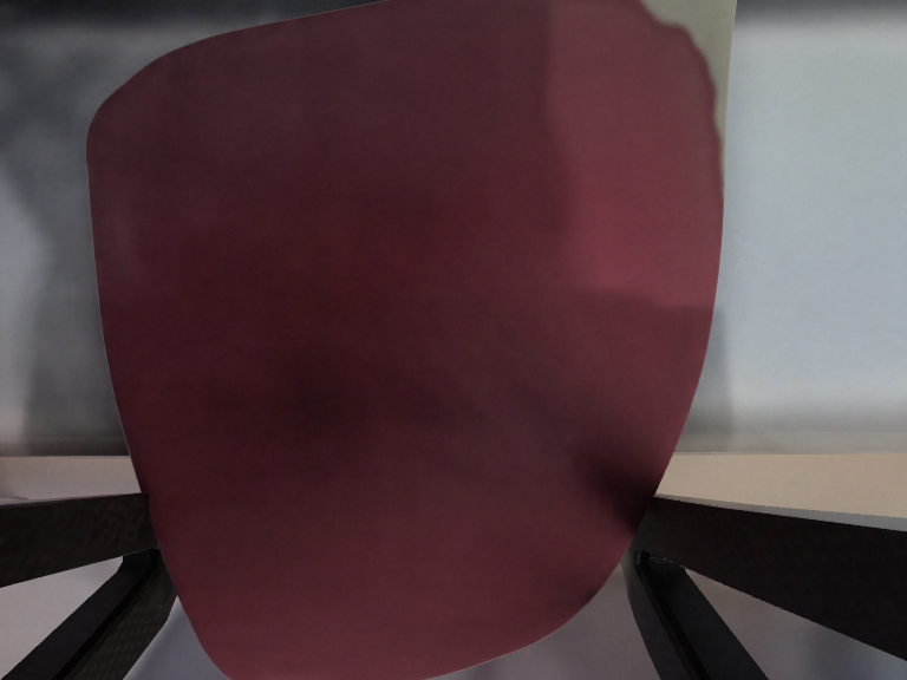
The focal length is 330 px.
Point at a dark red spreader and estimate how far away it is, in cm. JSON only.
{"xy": [337, 326], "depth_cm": 6.0}
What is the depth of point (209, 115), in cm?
6.8
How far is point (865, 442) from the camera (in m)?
0.065
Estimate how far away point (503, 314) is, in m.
0.059
